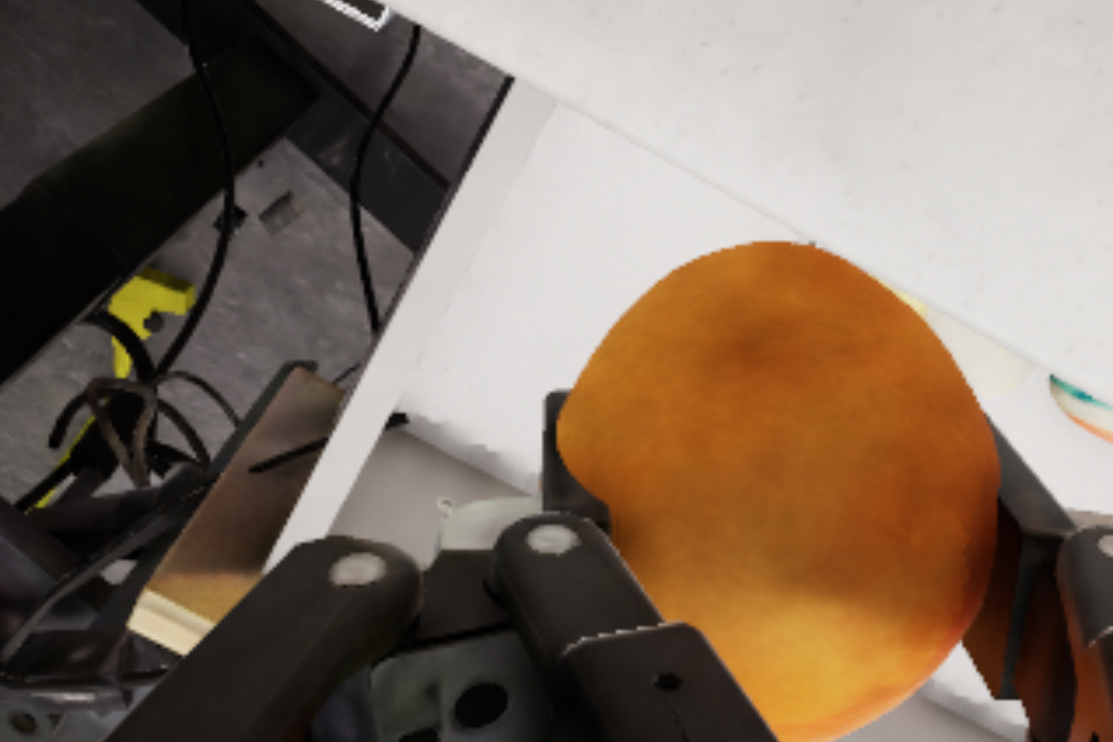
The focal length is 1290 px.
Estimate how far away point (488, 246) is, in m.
0.47
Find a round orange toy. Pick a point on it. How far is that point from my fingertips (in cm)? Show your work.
Where the fingertips would meet: pixel (750, 452), depth ~ 17.4 cm
Round orange toy: pixel (708, 439), depth ~ 13.4 cm
Ahead = object depth - fingertip depth = 13.4 - 17.4 = -4.0 cm
Right of the fingertips ~ -1.0 cm
Down from the fingertips ~ -0.6 cm
Distance = sqrt(ahead**2 + right**2 + down**2) = sqrt((-4.0)**2 + (-1.0)**2 + (-0.6)**2) = 4.2 cm
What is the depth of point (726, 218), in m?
0.46
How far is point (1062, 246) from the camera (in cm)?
27.8
